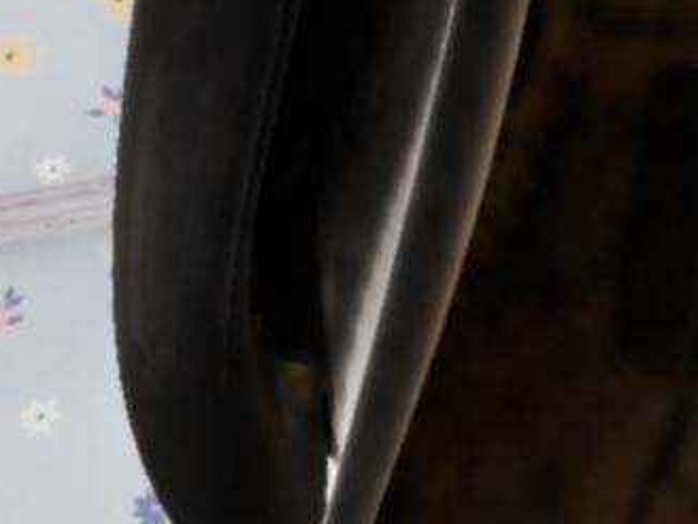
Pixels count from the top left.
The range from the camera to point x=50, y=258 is 792 mm.
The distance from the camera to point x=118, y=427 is 682 mm.
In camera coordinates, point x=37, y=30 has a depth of 669 mm.
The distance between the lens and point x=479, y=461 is 149 mm.
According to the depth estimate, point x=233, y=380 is 146 mm from the camera.
